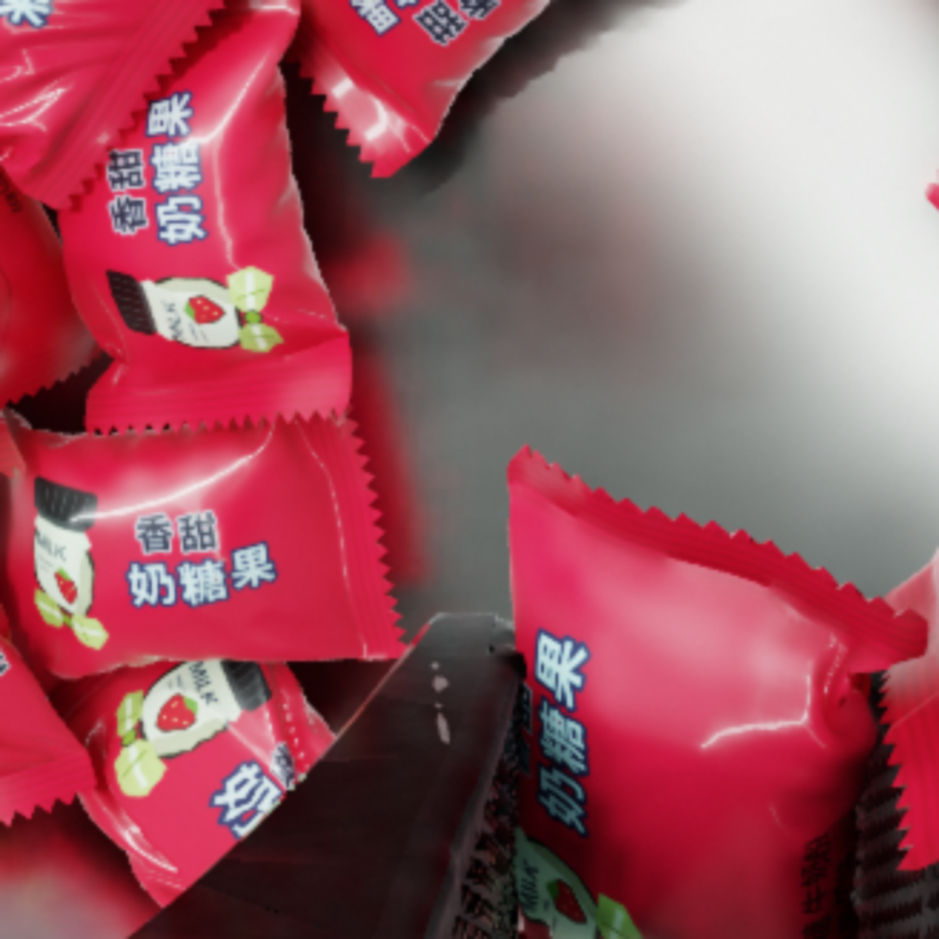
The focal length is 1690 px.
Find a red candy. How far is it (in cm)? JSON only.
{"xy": [636, 800], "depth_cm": 10.5}
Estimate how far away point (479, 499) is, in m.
0.181
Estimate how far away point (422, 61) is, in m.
0.154
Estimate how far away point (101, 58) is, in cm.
14.8
